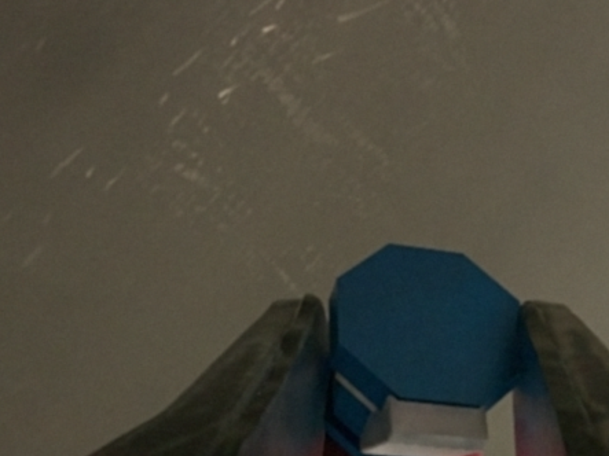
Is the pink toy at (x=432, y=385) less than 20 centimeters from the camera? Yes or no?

Yes.

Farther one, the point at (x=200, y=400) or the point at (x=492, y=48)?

The point at (x=492, y=48).

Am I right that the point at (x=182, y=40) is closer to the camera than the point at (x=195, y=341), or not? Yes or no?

Yes.

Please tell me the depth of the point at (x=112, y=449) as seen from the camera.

10.1 centimeters.

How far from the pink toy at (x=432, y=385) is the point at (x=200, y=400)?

3.1 centimeters.

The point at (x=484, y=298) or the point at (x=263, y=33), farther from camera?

The point at (x=263, y=33).

